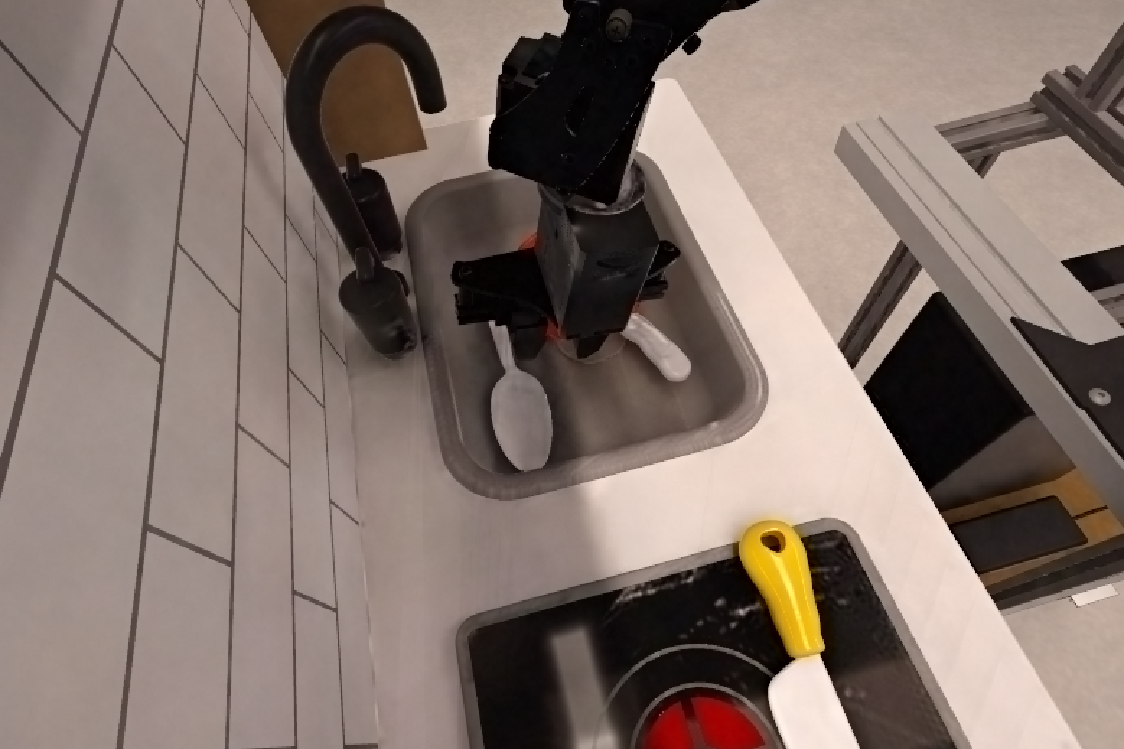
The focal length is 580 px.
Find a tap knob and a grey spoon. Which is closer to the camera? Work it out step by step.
Tap knob: pixel (372, 318), depth: about 29.7 cm
Grey spoon: pixel (510, 416), depth: about 36.3 cm
Compare the depths: 29.7 < 36.3
Answer: tap knob
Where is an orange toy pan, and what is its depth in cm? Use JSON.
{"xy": [660, 354], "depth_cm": 33.8}
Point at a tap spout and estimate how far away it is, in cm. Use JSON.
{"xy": [390, 26], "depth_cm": 26.1}
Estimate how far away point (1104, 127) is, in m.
0.35
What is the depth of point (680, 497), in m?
0.29
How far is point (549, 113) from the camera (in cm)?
16.9
